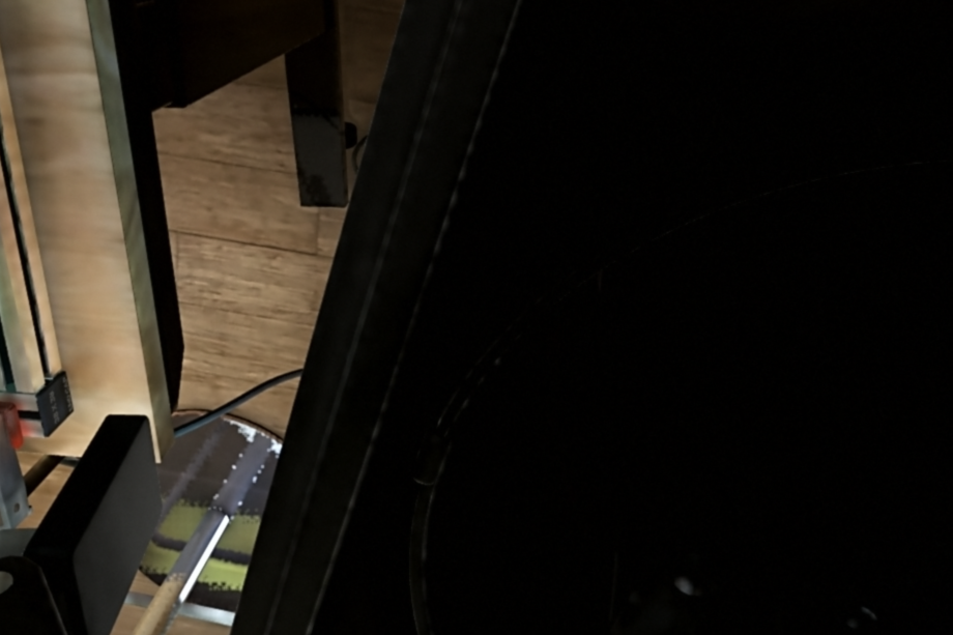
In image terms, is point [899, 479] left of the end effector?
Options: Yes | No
No

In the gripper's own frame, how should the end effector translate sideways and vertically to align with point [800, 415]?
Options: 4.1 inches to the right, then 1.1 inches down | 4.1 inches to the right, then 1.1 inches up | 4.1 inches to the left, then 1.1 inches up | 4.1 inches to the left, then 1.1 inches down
4.1 inches to the right, then 1.1 inches down

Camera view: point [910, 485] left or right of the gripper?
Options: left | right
right

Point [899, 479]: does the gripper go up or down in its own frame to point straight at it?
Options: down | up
down

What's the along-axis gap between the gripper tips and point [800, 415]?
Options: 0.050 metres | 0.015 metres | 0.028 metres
0.050 metres

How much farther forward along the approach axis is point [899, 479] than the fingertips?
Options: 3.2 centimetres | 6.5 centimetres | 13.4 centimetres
3.2 centimetres

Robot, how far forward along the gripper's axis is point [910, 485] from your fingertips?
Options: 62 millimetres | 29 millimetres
29 millimetres

